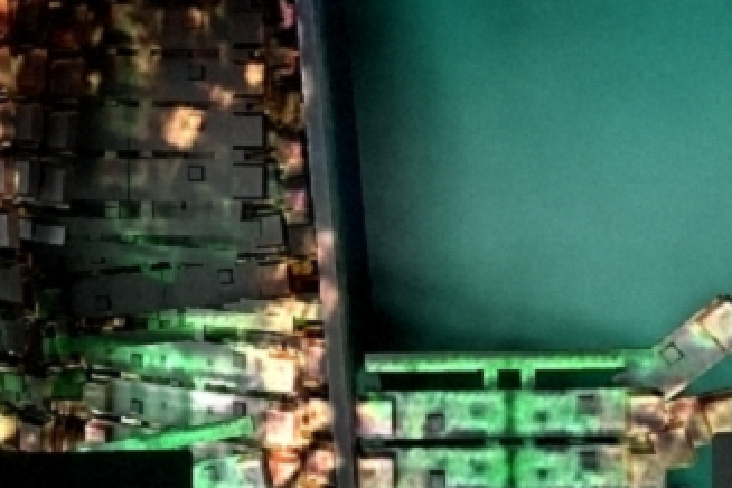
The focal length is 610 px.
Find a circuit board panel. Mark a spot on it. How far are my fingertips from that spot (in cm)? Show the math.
Where the fingertips would meet: at (451, 484), depth ≈ 9.9 cm
Circuit board panel: at (406, 477), depth ≈ 13.0 cm
Ahead = object depth - fingertip depth = 13.0 - 9.9 = 3.1 cm
Right of the fingertips ≈ -0.9 cm
Down from the fingertips ≈ 1.2 cm
Total distance = sqrt(ahead^2 + right^2 + down^2) = sqrt(3.1^2 + (-0.9)^2 + 1.2^2) = 3.4 cm
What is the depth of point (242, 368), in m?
0.145
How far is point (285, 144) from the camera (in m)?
0.151
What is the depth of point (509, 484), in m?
0.129
